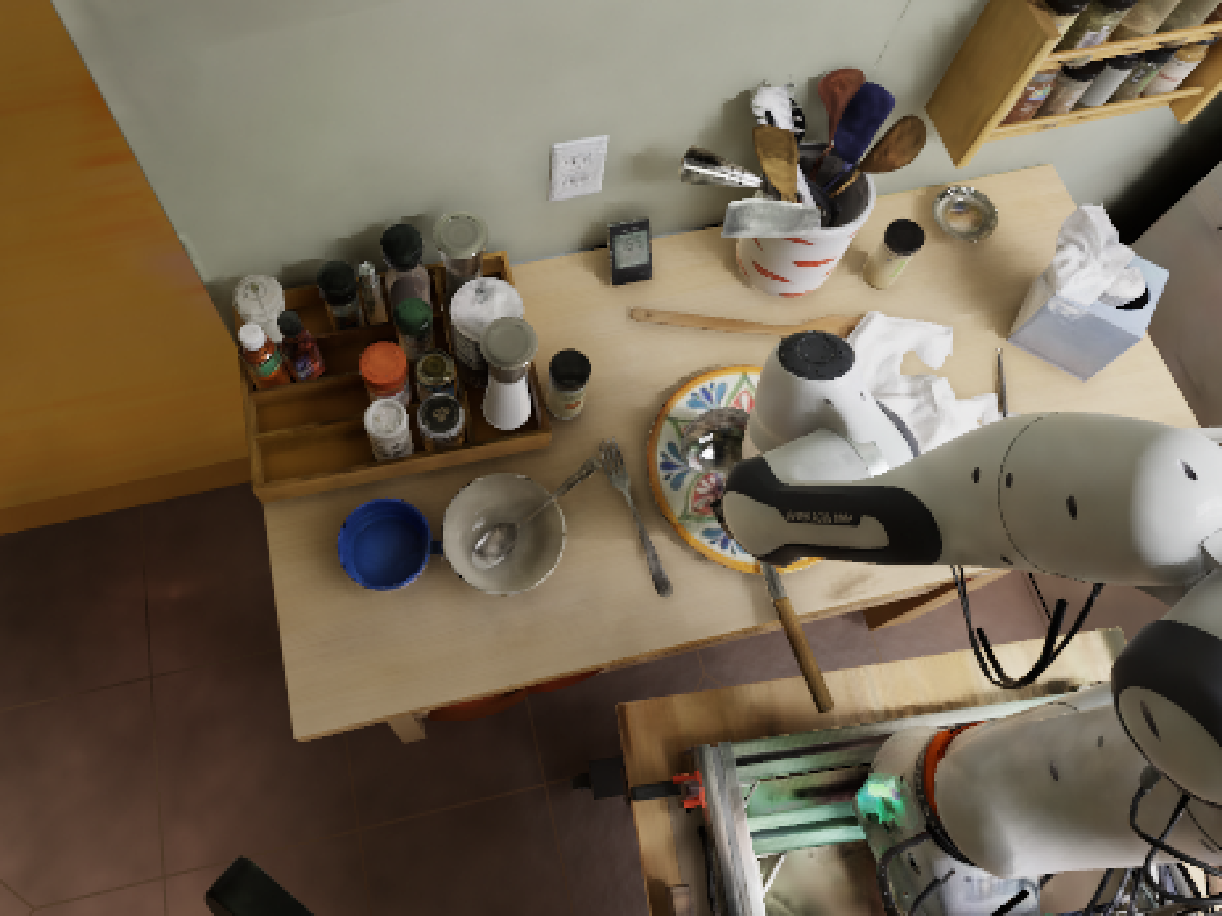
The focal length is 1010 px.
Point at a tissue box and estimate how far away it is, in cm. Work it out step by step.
Location: (1088, 323)
Endpoints: (1059, 369), (1120, 243)
Size in the image = sqrt((1120 - 1059)^2 + (369 - 243)^2) = 140 px
Physical size: about 18.6 cm
Distance from the camera = focal length * physical size / size in the image = 1010 * 18.6 / 140 = 134.2 cm
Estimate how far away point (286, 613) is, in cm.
118.1
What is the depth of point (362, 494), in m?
1.25
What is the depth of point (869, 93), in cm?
120.1
